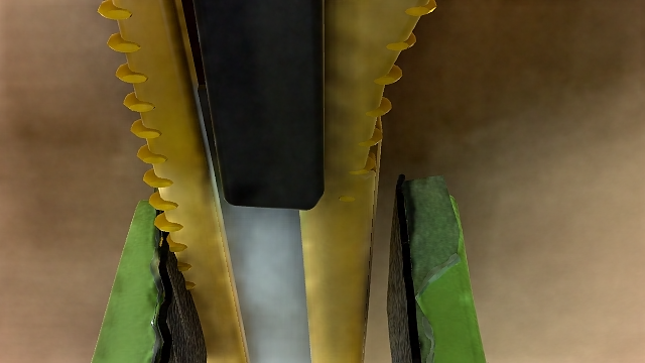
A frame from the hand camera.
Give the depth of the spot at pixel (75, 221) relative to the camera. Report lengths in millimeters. 133 millimeters.
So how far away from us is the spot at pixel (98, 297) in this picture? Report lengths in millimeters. 148 millimeters.
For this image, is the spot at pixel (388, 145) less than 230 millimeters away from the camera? Yep.
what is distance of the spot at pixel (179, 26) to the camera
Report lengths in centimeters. 7.0 centimeters.
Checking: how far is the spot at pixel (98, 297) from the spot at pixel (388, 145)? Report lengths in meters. 0.069 meters.
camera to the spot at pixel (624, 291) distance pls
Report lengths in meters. 0.144 meters.
